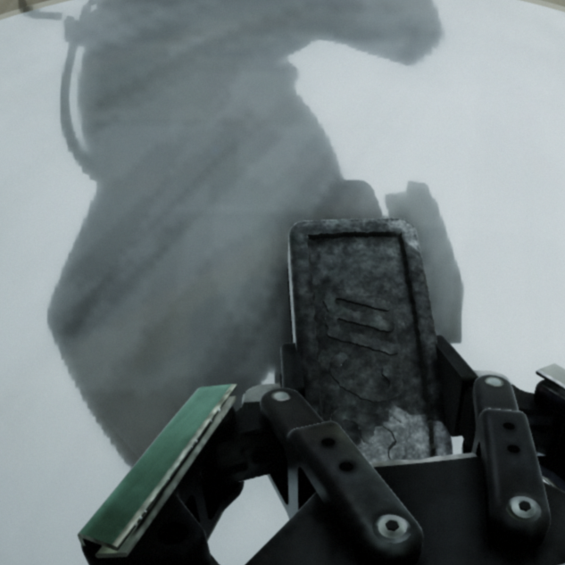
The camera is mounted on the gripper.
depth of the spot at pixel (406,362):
6 inches.
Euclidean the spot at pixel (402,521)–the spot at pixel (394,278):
4 inches.
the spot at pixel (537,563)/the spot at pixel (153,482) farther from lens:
The spot at pixel (153,482).
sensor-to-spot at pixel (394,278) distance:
7 inches.
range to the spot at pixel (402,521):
3 inches.
